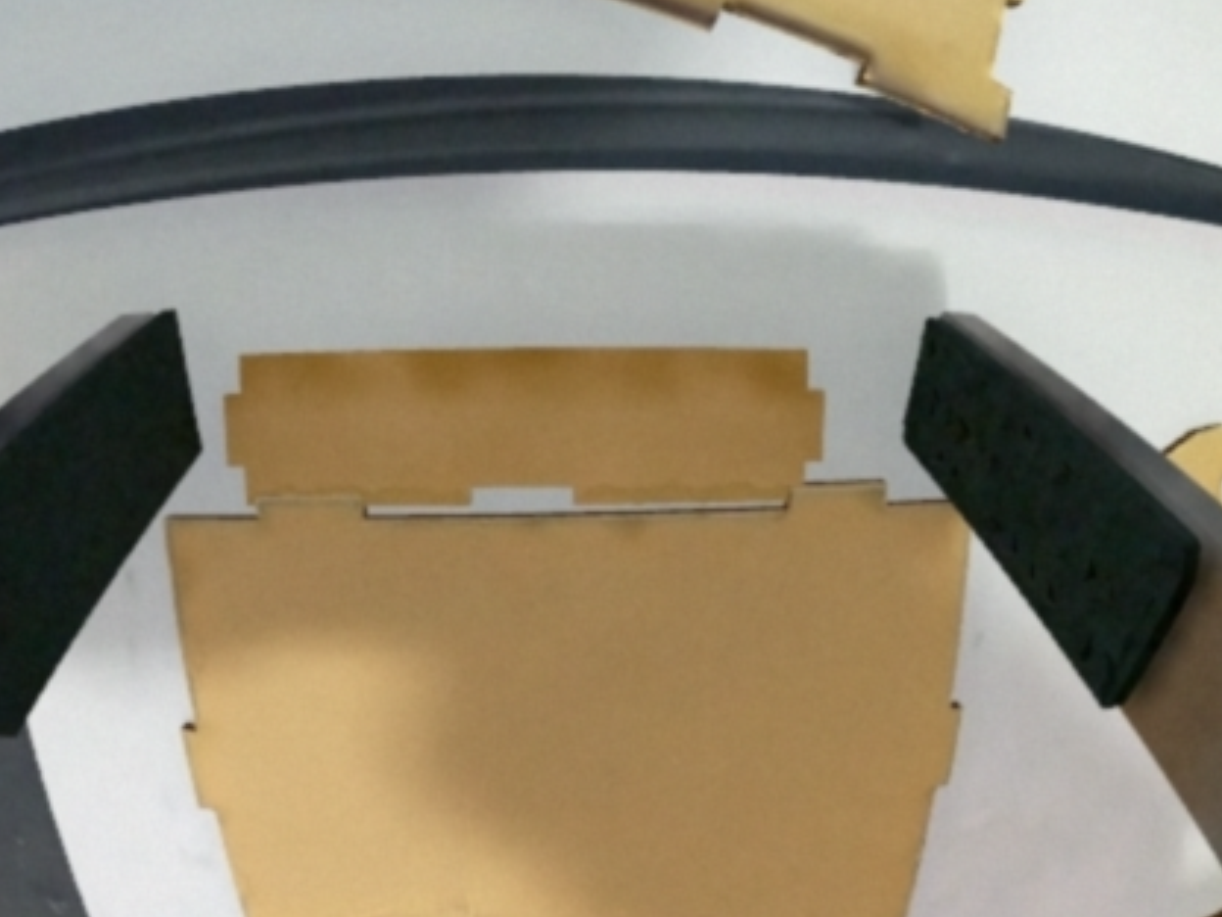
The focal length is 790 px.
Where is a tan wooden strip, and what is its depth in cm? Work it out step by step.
Pixel: (348, 421)
Endpoints: (226, 426), (821, 426)
Size in pixels = 821 − 226 = 595 px
Actual size ≈ 8.3 cm
Distance = focal length × actual size / size in pixels = 790 × 8.3 / 595 = 11.0 cm
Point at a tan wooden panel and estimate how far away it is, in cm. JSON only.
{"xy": [771, 712], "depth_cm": 11.1}
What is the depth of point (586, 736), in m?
0.110
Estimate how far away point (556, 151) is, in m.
0.090
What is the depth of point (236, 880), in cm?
11.2
